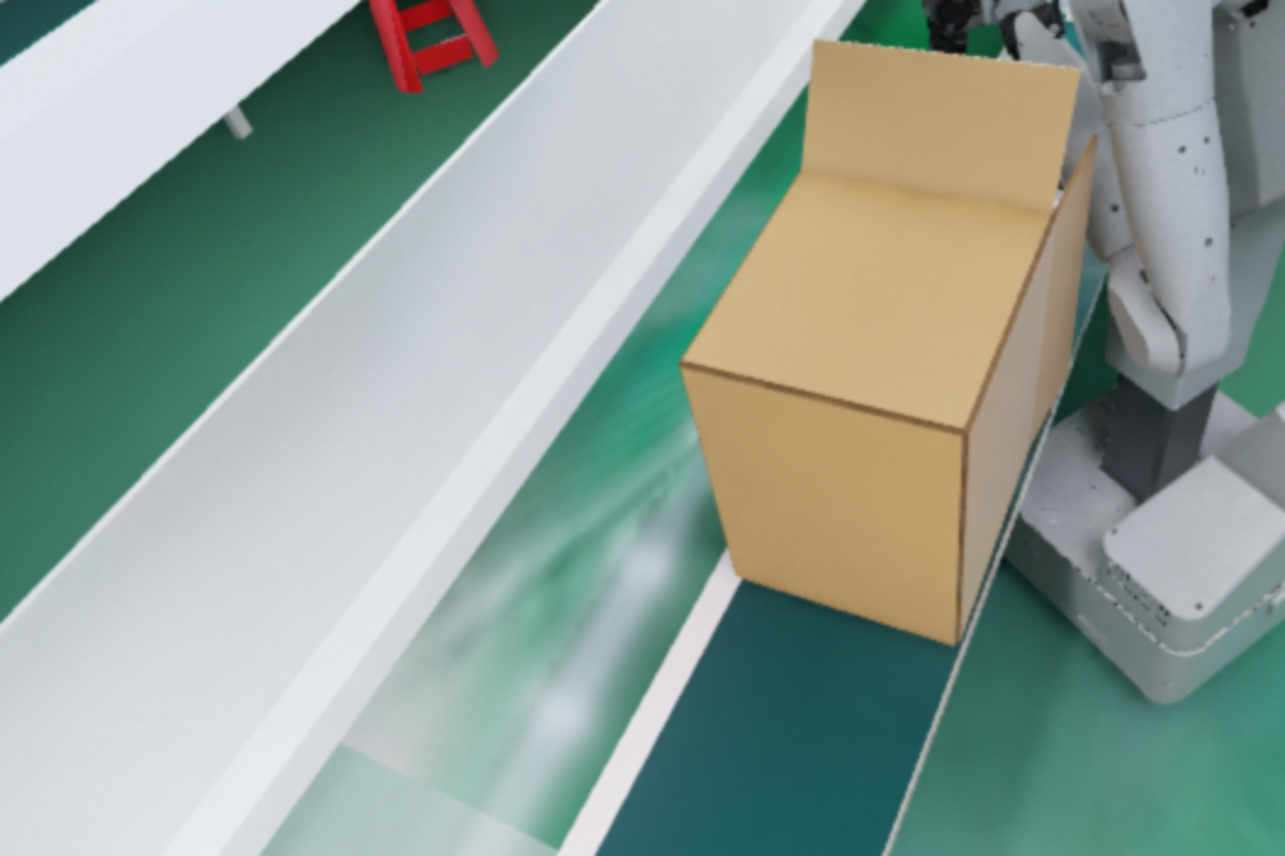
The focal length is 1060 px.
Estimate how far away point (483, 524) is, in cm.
116.4
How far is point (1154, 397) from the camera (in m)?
1.717
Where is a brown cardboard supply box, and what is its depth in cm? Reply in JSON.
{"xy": [884, 310], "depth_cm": 108.0}
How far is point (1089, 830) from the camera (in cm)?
184.4
